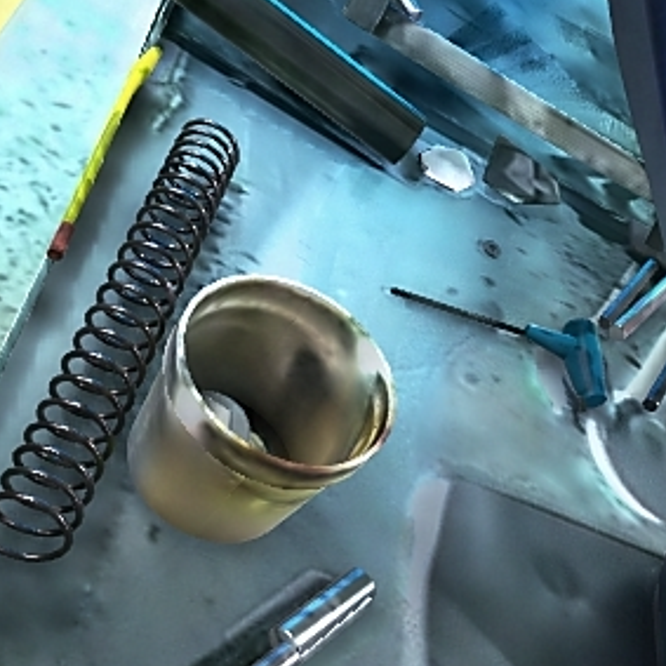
The estimated depth of the dark coil spring at (74, 497) from the camera is 397mm.
The estimated depth of the hollow metal cylinder at (236, 490) from the camera is 408mm.
The estimated depth of the dark metal pipe at (252, 31) from the camera is 619mm.
The estimated depth of point (518, 118) from the camera is 695mm.
The estimated depth of point (229, 165) from the camera is 559mm.
The estimated depth of point (198, 241) from the camera is 511mm.
